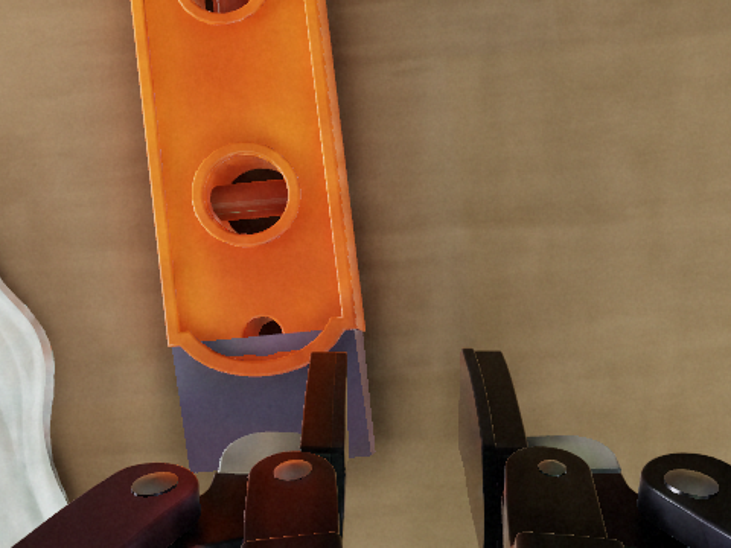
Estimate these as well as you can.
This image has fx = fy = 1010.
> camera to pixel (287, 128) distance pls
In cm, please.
approx. 23.0 centimetres
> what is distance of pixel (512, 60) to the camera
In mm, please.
approx. 248 millimetres
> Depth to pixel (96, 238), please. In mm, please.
approx. 245 millimetres
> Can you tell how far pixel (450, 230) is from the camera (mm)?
approx. 245 millimetres
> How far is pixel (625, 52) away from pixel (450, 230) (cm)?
approx. 6.2 centimetres
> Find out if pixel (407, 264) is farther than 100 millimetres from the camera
yep
